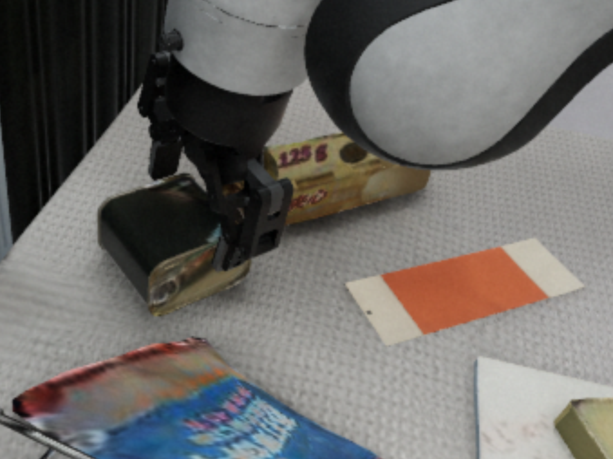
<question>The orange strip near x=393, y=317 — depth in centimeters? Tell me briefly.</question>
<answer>I'd say 59.9 cm.</answer>
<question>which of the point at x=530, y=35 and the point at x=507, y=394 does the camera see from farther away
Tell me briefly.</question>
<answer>Looks like the point at x=507, y=394.</answer>
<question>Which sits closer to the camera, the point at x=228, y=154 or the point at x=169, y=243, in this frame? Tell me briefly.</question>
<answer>It's the point at x=228, y=154.</answer>
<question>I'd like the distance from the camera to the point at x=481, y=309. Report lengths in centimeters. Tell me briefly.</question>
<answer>Approximately 62.3 cm.</answer>
